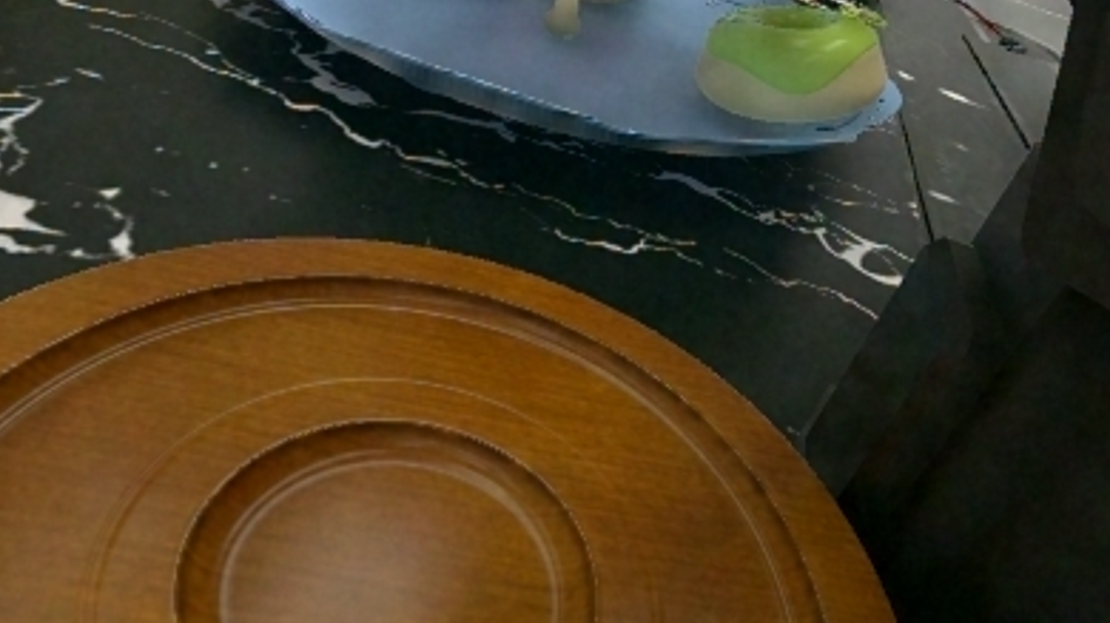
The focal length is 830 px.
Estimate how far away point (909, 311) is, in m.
0.108
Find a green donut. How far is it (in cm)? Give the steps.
Pixel: (761, 49)
Edge pixels: (697, 64), (884, 64)
Size in pixels = 884 - 697 = 187 px
Actual size ≈ 6.6 cm
Distance = focal length × actual size / size in pixels = 830 × 6.6 / 187 = 29.3 cm
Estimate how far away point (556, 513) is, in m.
0.096
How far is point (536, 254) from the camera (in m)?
0.204
